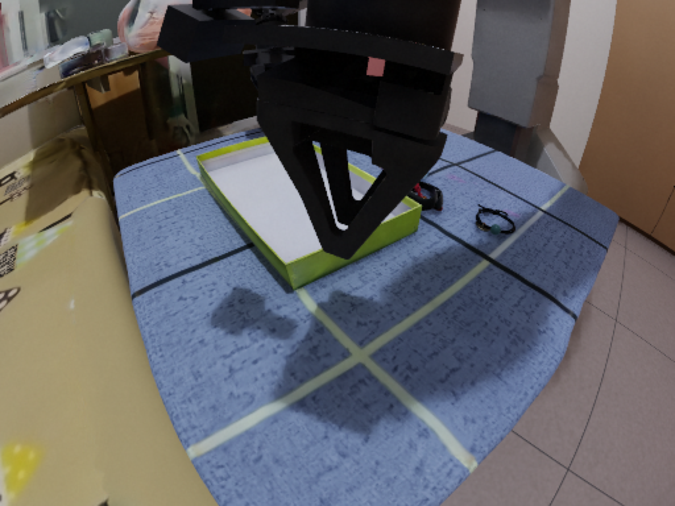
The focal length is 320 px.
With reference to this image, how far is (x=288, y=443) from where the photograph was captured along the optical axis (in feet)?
0.55

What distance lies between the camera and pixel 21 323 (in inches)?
11.19

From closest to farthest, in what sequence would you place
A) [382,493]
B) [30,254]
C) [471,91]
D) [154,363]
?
1. [382,493]
2. [154,363]
3. [30,254]
4. [471,91]

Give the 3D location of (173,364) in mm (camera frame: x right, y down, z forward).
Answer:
(-120, 81, 205)

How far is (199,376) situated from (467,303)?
21.9 centimetres

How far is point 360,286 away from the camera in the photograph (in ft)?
0.90

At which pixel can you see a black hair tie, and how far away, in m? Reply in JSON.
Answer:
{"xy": [492, 229], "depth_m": 0.332}

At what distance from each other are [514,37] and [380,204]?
0.69 metres

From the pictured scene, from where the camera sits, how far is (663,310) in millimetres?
809

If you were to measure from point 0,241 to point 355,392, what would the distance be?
779 mm

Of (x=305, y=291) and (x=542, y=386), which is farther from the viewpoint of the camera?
(x=305, y=291)

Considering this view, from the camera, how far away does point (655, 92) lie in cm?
84.1

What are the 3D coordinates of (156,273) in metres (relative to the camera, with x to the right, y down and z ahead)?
(-0.174, 0.020, 0.276)

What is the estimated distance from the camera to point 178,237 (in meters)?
0.32

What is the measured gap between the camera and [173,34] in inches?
4.39

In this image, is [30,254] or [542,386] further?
[30,254]

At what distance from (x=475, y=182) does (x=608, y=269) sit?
3.589ft

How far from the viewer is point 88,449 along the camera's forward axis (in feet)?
0.61
